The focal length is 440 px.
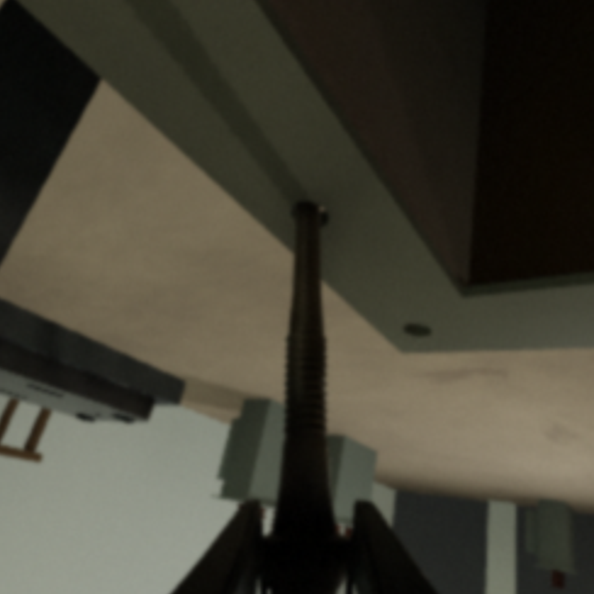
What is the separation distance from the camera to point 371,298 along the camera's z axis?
0.16 meters

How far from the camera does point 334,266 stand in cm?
14.7

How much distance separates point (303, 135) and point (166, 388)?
0.461 ft

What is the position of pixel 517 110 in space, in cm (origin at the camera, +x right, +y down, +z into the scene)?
(8.4, -6.7, 16.9)

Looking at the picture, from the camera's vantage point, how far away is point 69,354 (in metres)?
0.17

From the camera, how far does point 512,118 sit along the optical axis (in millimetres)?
169

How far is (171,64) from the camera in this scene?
96 millimetres

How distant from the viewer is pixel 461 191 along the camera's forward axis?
0.491 ft

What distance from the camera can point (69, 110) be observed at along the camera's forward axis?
0.21 m

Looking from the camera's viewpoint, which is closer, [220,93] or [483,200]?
[220,93]

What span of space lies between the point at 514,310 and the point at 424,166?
0.06m

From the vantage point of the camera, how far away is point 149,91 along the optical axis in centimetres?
10.4

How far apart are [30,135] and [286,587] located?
20.1 cm

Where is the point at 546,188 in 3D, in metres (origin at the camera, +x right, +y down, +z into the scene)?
(0.082, -0.033, 0.143)

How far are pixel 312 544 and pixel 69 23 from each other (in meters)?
0.11
